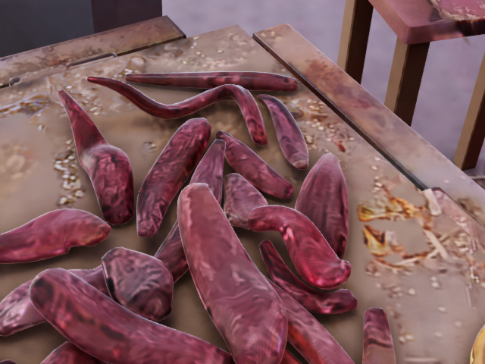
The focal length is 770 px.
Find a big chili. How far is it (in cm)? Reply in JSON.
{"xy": [246, 296], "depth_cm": 41.4}
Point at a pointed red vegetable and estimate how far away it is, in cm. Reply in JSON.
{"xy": [112, 161], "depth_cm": 48.8}
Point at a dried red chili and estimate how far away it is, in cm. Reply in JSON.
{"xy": [197, 135], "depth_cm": 52.7}
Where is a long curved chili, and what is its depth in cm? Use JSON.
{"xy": [198, 100], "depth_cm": 56.3}
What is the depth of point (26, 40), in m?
0.82
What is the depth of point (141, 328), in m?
0.40
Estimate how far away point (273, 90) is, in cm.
59.9
